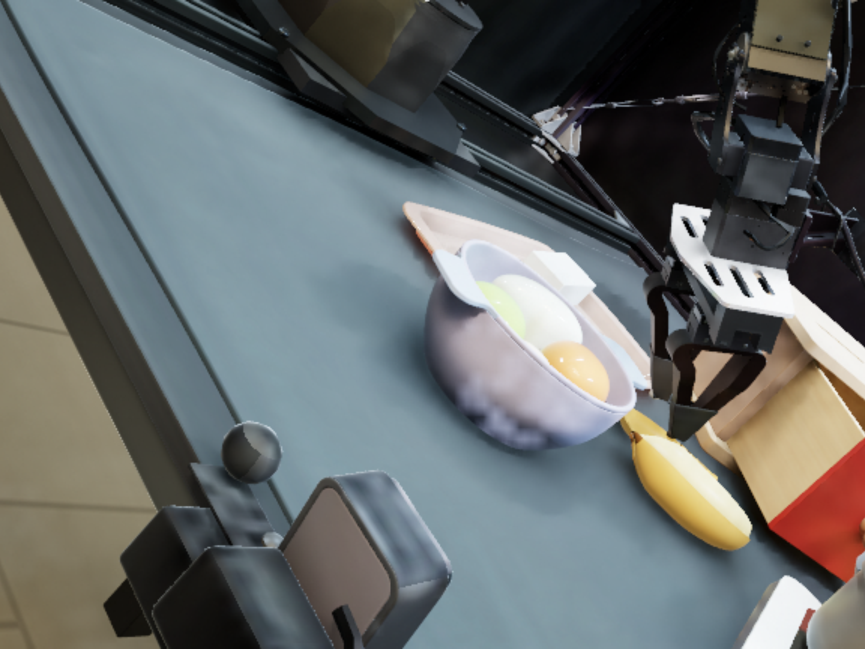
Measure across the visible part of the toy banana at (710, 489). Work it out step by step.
True size ≈ 7.7 cm
Edges: (657, 437), (750, 528)
Size in the image = √((750 - 657)² + (528 - 437)²) = 130 px
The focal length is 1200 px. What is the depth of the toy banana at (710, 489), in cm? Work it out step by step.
Distance = focal length · true size / size in the image = 1200 · 7.7 / 130 = 71.1 cm
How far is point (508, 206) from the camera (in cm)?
98.3
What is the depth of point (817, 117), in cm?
66.6
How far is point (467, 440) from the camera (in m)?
0.569
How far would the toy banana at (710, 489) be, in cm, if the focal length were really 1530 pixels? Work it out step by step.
Distance = focal length · true size / size in the image = 1530 · 7.7 / 130 = 90.6 cm
